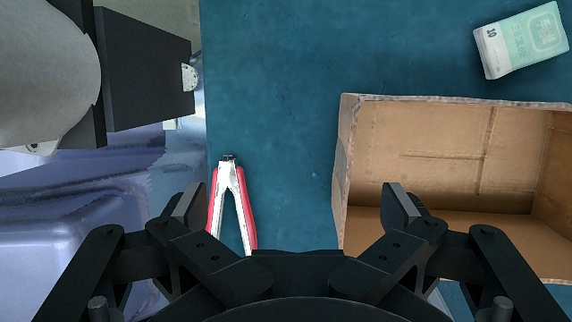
For the surface at x=538, y=111 versus the surface at x=530, y=260, the item nearer the tool tip is the surface at x=530, y=260.
The remaining forward travel before the fingers are even with the surface at x=345, y=239 is 13.2 cm.
From the hand's current position, the surface at x=345, y=239 is to the right.
